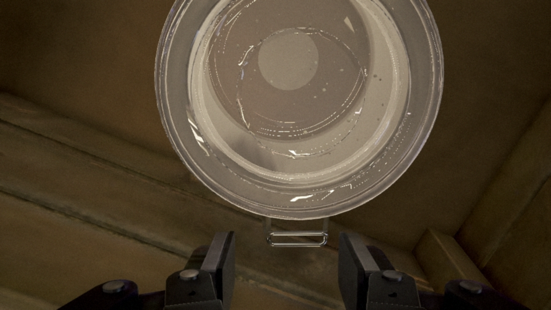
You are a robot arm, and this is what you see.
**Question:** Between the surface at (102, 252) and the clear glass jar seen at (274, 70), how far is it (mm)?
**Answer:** 92 millimeters

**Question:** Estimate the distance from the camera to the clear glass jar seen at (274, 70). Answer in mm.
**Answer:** 125 millimeters

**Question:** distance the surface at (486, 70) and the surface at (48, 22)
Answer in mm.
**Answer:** 245 millimeters

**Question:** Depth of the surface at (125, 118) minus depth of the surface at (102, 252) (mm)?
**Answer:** 87 millimeters

